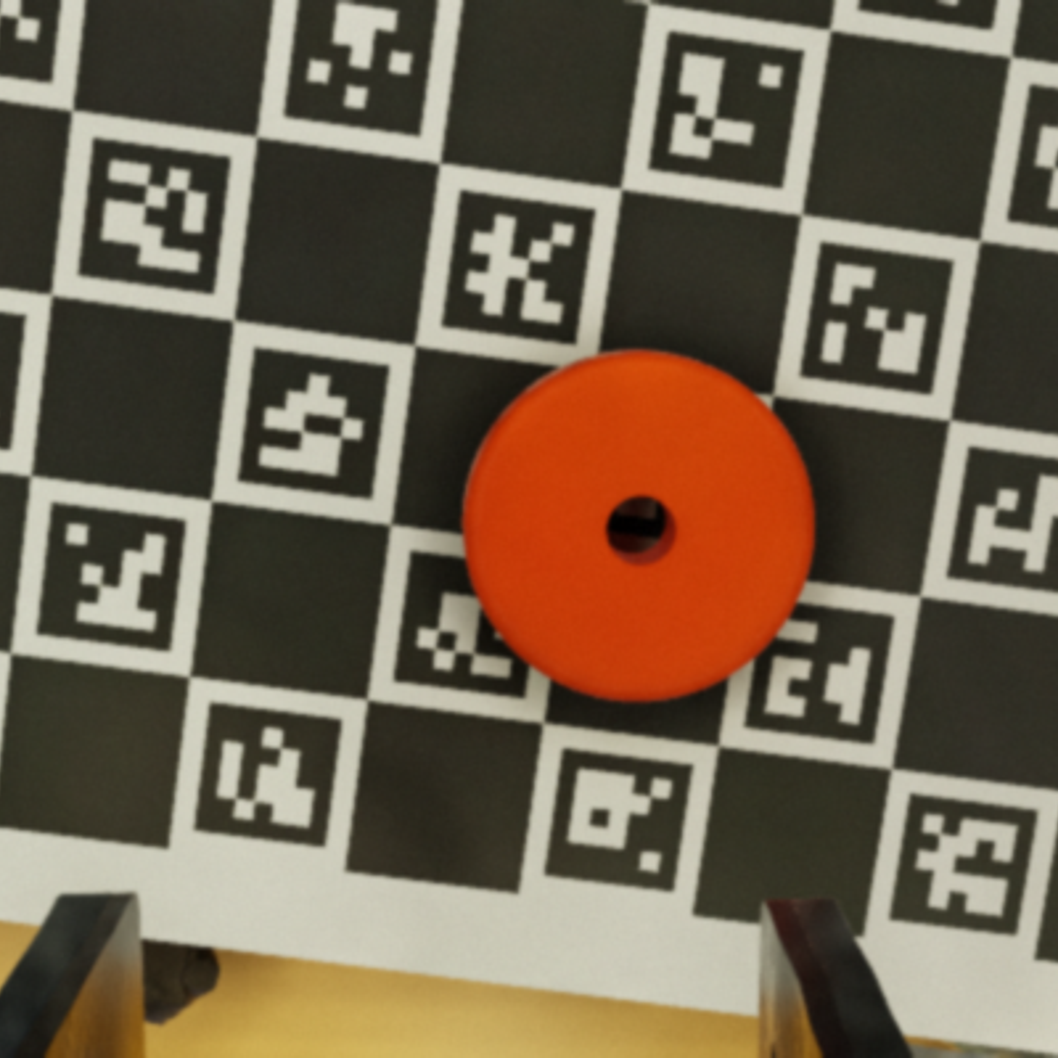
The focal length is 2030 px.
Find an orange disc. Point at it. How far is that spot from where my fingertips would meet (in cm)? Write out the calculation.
Where the fingertips would meet: pixel (452, 986), depth ≈ 18.5 cm
Orange disc: pixel (755, 532), depth ≈ 21.8 cm
Forward = object depth - fingertip depth = 21.8 - 18.5 = 3.3 cm
Right of the fingertips ≈ 3.2 cm
Down from the fingertips ≈ -4.1 cm
Total distance = sqrt(forward^2 + right^2 + down^2) = sqrt(3.3^2 + 3.2^2 + (-4.1)^2) = 6.2 cm
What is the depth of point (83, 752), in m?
0.228
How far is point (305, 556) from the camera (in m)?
0.226
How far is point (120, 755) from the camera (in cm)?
22.8
